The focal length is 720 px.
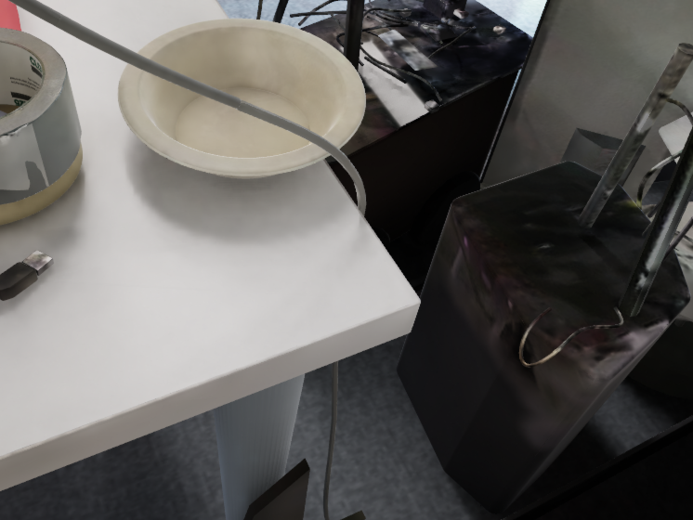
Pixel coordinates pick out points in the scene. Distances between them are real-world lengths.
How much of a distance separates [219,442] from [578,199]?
596mm

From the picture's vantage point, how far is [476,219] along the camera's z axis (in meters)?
0.903

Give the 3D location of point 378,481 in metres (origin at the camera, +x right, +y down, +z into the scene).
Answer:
(0.049, 0.340, 1.116)

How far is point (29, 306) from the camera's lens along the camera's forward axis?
0.386 metres

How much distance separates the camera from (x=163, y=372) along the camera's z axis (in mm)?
371

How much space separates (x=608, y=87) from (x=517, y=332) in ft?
1.607

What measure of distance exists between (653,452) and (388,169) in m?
0.629

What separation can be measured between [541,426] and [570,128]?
52.4 cm

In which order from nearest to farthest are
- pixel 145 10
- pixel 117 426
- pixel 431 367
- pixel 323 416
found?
1. pixel 117 426
2. pixel 145 10
3. pixel 431 367
4. pixel 323 416

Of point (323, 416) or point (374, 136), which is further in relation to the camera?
point (323, 416)

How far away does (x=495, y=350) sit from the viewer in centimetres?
89.0

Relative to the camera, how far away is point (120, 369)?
0.370 m

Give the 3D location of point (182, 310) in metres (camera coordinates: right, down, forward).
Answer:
(-0.091, 0.028, 0.396)

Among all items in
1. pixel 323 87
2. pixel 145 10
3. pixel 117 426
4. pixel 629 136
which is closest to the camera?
pixel 117 426

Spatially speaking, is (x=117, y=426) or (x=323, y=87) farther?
(x=323, y=87)

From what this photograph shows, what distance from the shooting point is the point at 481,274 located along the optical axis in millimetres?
880

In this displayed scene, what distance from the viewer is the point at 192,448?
43.71 inches

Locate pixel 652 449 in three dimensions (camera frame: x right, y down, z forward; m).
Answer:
(0.481, 0.299, 1.159)

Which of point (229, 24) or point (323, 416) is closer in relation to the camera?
point (229, 24)

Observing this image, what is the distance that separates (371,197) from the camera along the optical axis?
1139mm

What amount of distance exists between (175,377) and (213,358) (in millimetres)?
22

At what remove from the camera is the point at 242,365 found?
380mm

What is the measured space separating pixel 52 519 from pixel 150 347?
784 millimetres
